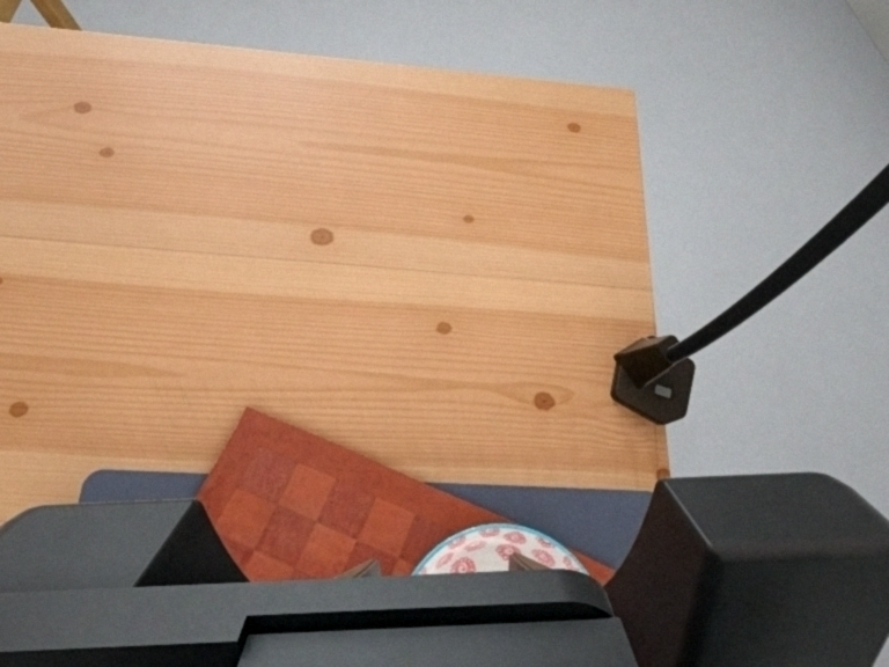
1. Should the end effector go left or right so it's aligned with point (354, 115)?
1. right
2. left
2.
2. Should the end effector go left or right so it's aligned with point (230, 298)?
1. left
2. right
1.
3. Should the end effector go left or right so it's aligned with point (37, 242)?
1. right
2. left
2.
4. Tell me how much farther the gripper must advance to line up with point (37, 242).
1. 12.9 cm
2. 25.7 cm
2.
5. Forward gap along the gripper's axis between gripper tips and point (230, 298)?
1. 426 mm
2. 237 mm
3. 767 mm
2.
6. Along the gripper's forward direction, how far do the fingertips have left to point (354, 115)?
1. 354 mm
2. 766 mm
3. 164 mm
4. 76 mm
1.
